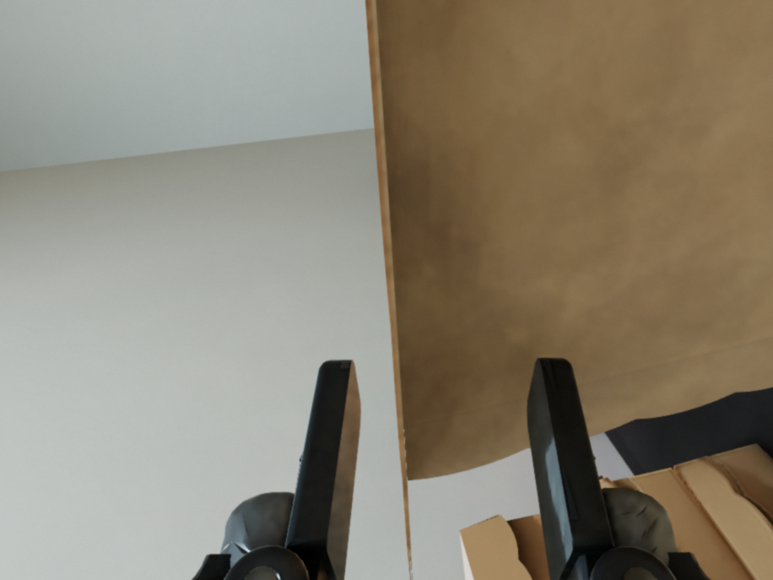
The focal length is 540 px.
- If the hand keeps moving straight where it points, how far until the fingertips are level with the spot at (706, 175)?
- Approx. 0.034 meters.
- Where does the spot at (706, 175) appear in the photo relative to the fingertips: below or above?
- In the photo, the spot at (706, 175) is above the fingertips.
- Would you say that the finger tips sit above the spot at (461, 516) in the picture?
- Yes.
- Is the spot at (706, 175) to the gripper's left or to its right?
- That's right.
